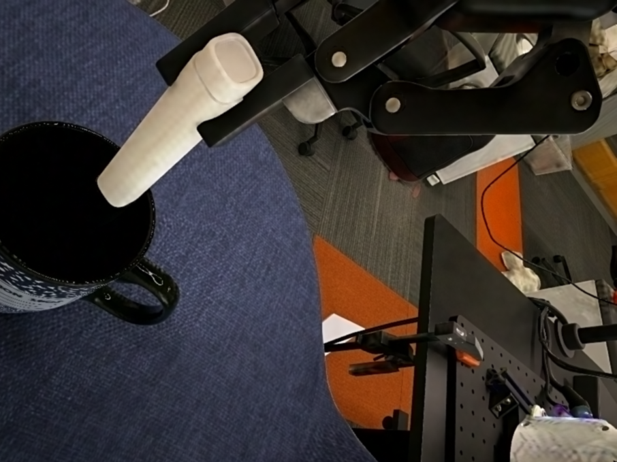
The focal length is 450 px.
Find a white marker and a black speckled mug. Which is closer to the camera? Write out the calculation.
White marker: at (185, 103), depth ≈ 13.0 cm
Black speckled mug: at (13, 222), depth ≈ 32.3 cm
Compare the depths: 13.0 < 32.3
Closer: white marker
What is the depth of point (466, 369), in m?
0.54
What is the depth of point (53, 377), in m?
0.34
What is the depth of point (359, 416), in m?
1.62
